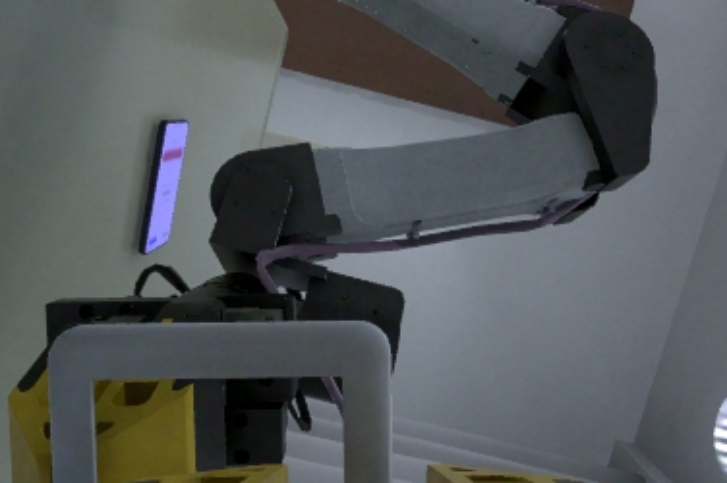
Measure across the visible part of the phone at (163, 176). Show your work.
Real size ≈ 15.6 cm
Endpoints: (151, 251), (174, 119)
Size in the image = sqrt((174 - 151)^2 + (251 - 119)^2) = 134 px
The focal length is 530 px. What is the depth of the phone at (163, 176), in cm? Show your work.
Depth = focal length * real size / size in the image = 530 * 15.6 / 134 = 61.7 cm
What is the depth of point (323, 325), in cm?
13.3
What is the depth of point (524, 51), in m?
0.37
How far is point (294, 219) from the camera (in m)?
0.30
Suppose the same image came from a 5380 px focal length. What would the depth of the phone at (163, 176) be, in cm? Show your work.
Depth = focal length * real size / size in the image = 5380 * 15.6 / 134 = 626.3 cm
